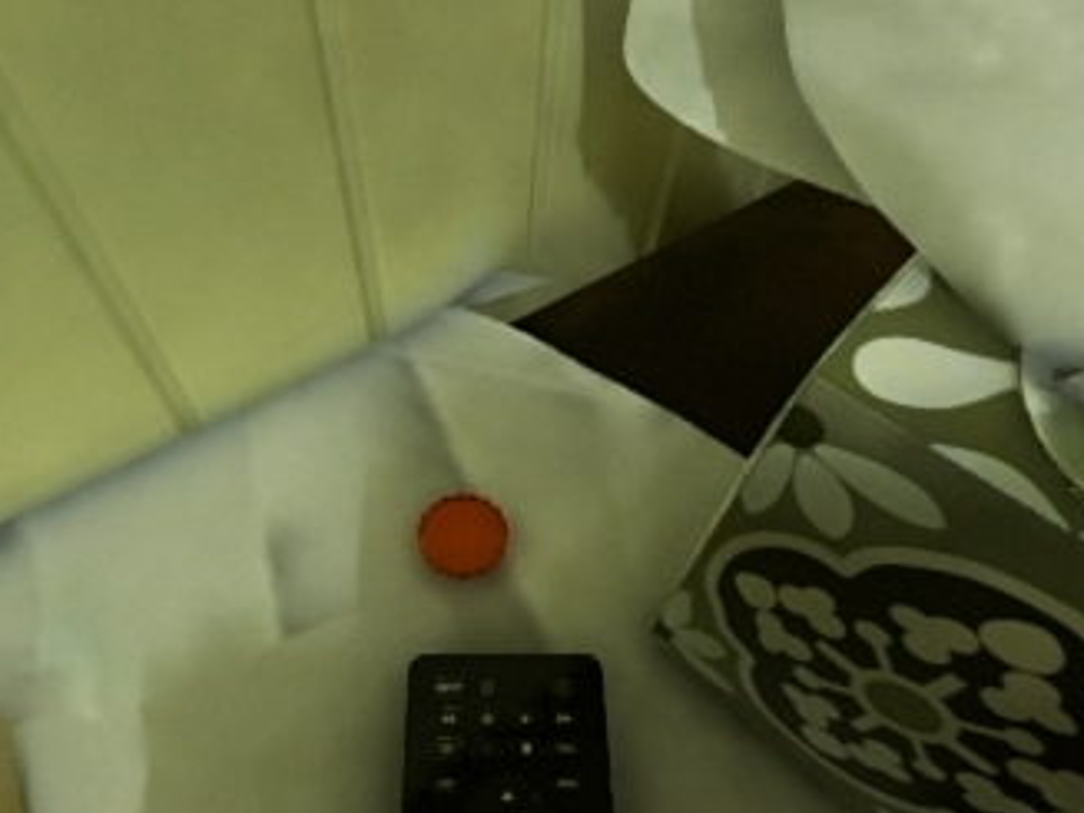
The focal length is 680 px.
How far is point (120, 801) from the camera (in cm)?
19.6
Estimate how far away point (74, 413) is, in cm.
22.7
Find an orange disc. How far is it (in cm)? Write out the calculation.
Pixel: (452, 539)
Edges: (418, 535), (506, 535)
Span in the image = 506 − 418 = 88 px
Actual span ≈ 3.1 cm
Depth = focal length × actual span / span in the image = 680 × 3.1 / 88 = 24.0 cm
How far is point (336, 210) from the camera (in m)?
0.231
